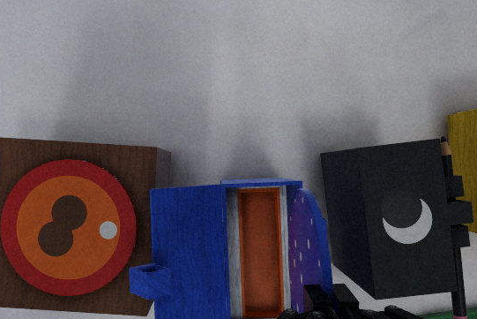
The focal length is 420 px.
Q1. What left-right and up-down translation of the end effector aligns it with the moon box @ [377, 239], leaving depth alone? [centimeters]
A1. 5.8 cm right and 0.4 cm up should do it.

Q2. How far is the brown block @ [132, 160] from where the fingertips are? [centimeters]
A2. About 15.6 cm from the brown block.

Q3. Along the line the hand is pointing, how far ahead of the fingertips does the moon box @ [377, 239] lie? [centimeters]
A3. 8.3 cm along the approach axis.

